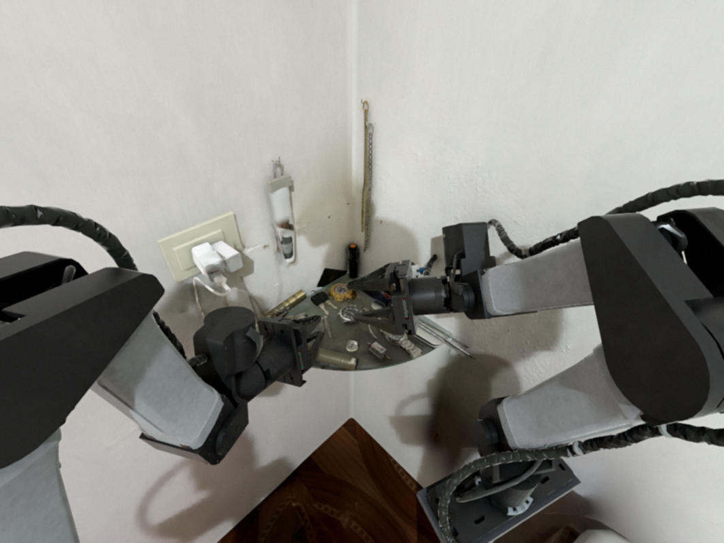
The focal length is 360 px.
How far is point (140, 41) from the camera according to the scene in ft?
1.26

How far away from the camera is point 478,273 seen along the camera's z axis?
42.1cm

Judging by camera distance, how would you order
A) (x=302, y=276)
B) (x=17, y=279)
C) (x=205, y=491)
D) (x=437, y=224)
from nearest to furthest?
1. (x=17, y=279)
2. (x=437, y=224)
3. (x=302, y=276)
4. (x=205, y=491)

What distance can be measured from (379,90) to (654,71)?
0.36m

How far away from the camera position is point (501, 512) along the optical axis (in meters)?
0.45

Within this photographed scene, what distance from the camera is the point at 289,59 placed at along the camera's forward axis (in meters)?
0.51

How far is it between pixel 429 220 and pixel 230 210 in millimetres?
322

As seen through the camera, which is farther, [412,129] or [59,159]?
[412,129]

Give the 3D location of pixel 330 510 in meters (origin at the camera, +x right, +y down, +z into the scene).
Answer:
(-0.093, 0.722, 1.101)

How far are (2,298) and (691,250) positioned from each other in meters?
0.45

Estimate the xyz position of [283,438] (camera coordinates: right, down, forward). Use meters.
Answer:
(-0.220, 0.471, 1.032)

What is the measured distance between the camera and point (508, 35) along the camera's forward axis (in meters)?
0.41

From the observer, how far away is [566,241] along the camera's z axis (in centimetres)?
32.0

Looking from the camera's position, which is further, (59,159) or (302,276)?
(302,276)

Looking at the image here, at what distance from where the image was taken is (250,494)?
1048mm

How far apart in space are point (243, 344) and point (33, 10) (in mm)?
358

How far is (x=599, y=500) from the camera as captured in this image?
2.054 feet
